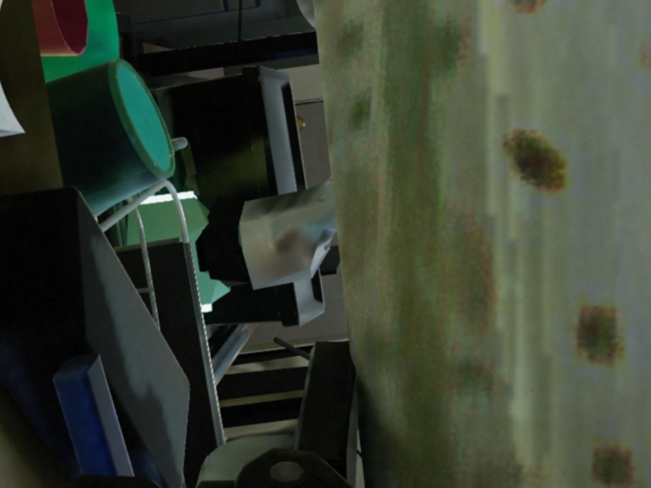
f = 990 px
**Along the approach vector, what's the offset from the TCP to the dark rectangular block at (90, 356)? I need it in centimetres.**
Estimated 15.2 cm.

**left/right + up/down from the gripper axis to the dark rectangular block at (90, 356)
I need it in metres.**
It's 0.130 m left and 0.066 m down.

